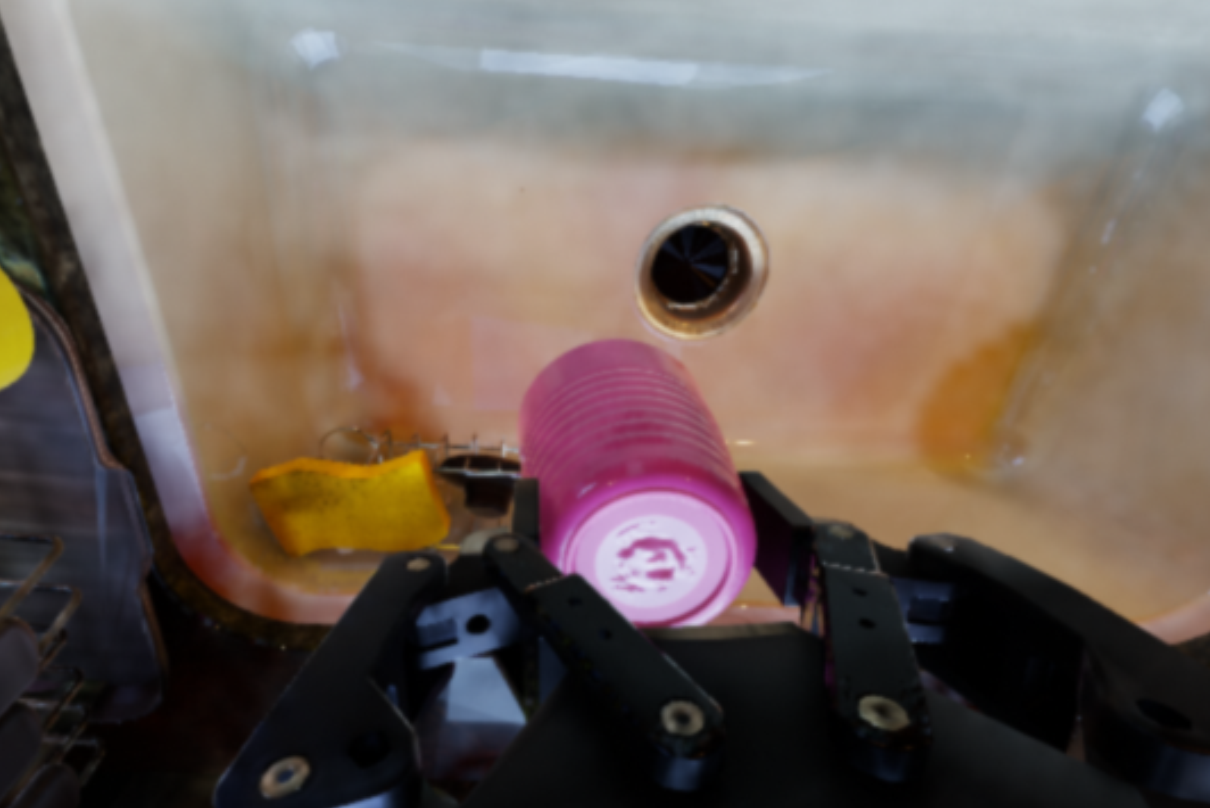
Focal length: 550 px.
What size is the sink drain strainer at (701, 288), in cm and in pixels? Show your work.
True size ≈ 11.3 cm
Opposite edges: (701, 204), (701, 336)
Size in the image = 336 - 204 = 132 px
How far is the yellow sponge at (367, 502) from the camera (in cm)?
36.5
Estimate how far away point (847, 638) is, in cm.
8.3
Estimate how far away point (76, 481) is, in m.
0.285
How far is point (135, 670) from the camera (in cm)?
35.0
